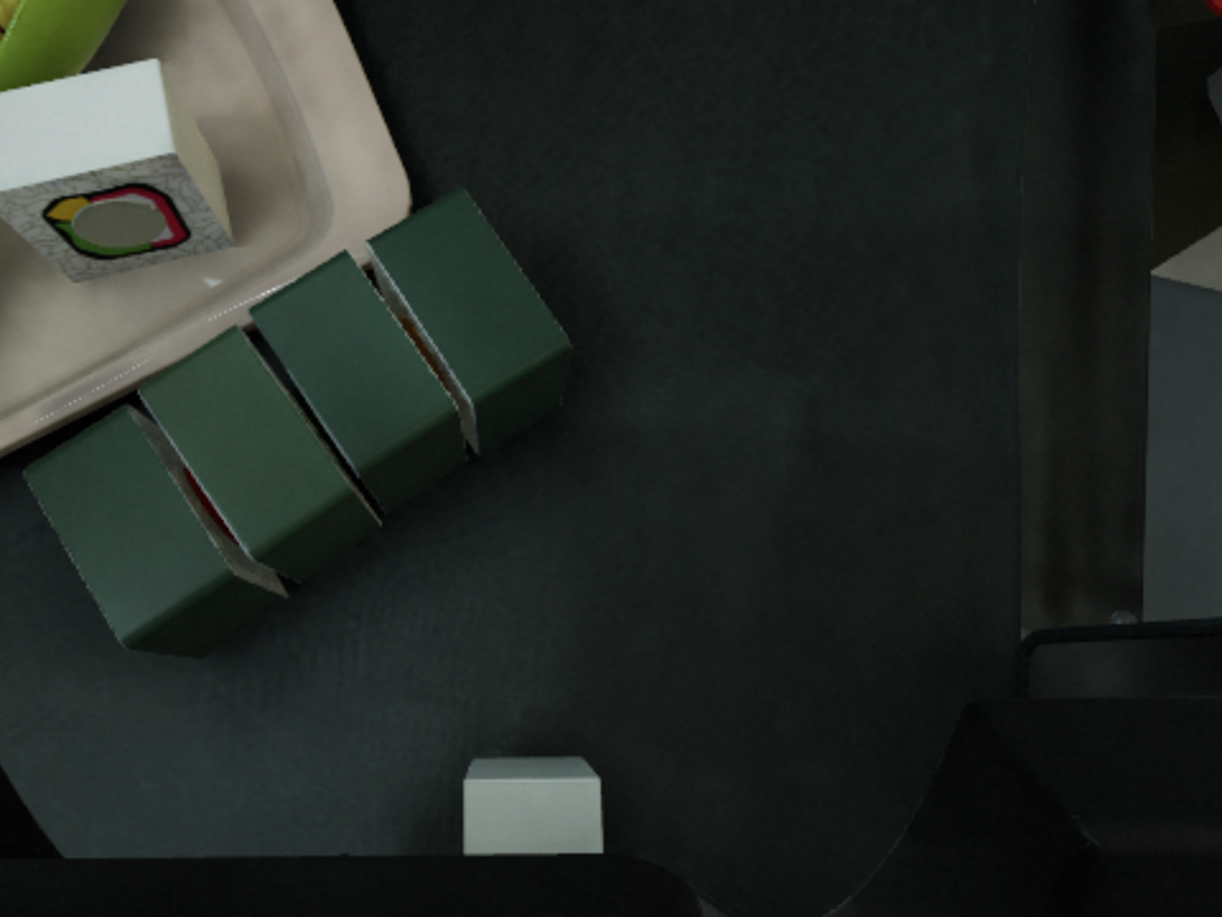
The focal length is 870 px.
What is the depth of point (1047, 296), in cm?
19.3
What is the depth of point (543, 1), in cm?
21.3
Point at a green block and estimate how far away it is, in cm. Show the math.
Pixel: (421, 444)
Opposite edges: (297, 277), (433, 481)
Span in the image = √((433 - 297)² + (481 - 277)²) = 245 px
True span ≈ 4.7 cm
Depth = focal length × true span / span in the image = 870 × 4.7 / 245 = 16.7 cm
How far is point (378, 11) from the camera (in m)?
0.213
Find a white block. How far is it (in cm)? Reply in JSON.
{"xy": [115, 151], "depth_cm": 16.1}
